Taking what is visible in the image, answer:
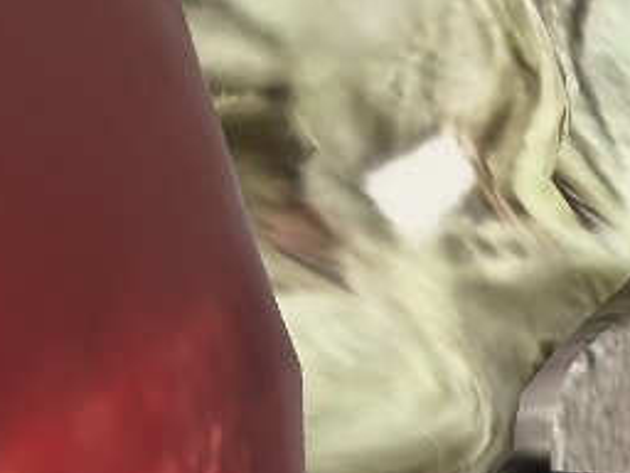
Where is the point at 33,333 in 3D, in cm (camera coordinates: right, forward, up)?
(-5.4, 116.6, -1.9)

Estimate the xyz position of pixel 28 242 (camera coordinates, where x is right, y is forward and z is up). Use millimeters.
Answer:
(-55, 1178, -1)

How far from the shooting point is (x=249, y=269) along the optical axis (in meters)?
1.264

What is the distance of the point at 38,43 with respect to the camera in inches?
47.90

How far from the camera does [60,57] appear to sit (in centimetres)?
122.2

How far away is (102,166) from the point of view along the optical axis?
1.216 meters

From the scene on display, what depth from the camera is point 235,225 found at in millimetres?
1264

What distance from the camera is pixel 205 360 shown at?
48.29 inches

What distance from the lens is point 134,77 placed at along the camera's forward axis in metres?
1.245

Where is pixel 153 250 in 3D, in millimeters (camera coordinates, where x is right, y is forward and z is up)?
(-32, 1222, -3)

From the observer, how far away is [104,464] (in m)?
1.176

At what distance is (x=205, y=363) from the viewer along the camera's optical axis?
1.226 meters
